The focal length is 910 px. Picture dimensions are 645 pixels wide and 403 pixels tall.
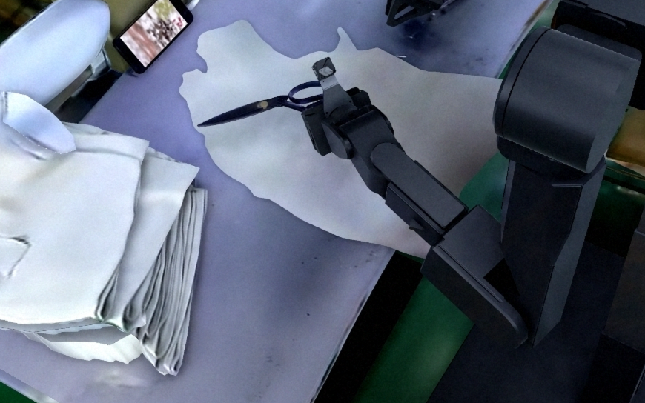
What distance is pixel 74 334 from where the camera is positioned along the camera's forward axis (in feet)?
4.221

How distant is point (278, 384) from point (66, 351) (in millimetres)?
314

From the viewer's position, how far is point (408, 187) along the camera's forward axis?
1216 millimetres

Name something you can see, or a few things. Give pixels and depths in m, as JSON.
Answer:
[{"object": "black smartphone", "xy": [152, 22], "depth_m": 1.670}, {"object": "white sleeve board", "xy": [64, 38], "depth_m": 1.507}, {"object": "dark scissors", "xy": [273, 102], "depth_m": 1.465}]

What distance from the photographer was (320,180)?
1.477m

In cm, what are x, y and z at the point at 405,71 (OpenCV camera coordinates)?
(14.6, -22.8, 159.2)

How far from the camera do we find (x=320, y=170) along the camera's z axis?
58.59 inches

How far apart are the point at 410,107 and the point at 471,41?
0.187m

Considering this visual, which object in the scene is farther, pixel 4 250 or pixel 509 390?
pixel 509 390

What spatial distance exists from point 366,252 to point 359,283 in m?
0.055

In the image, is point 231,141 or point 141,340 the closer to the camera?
point 141,340

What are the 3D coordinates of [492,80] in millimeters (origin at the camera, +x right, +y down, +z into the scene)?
(292, -208, 1557)

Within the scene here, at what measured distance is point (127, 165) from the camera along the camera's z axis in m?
1.435

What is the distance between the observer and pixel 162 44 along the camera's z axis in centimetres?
168.4

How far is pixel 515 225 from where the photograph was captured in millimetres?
1039

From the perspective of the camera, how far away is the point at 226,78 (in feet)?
5.353

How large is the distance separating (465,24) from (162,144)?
0.585 metres

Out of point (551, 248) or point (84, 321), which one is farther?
point (84, 321)
